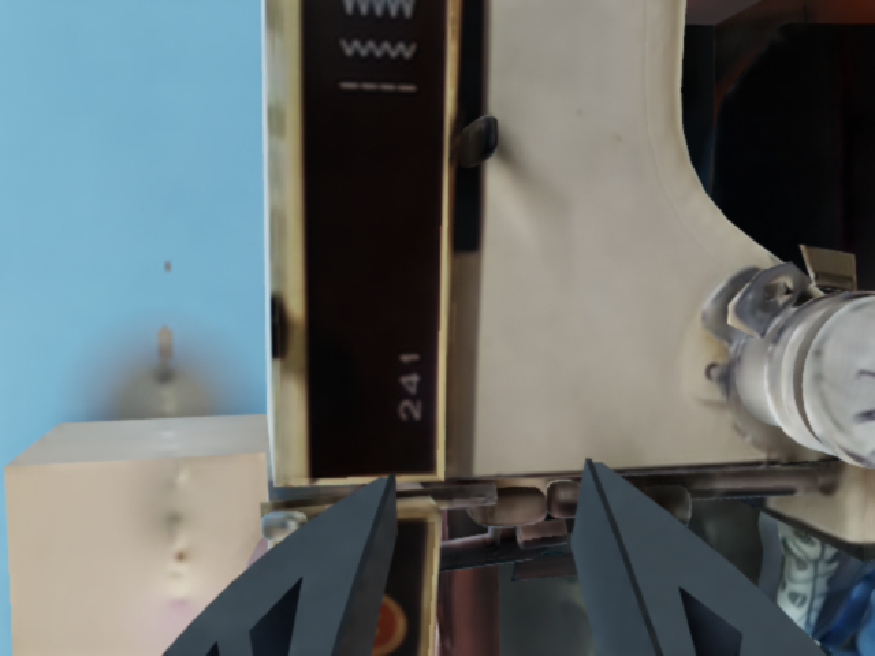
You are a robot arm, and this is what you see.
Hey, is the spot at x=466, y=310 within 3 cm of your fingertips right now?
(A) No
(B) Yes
A
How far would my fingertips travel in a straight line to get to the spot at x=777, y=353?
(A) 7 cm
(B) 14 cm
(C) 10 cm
A
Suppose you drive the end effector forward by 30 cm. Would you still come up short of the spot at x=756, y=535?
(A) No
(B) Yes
A
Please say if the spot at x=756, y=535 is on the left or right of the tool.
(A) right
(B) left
A
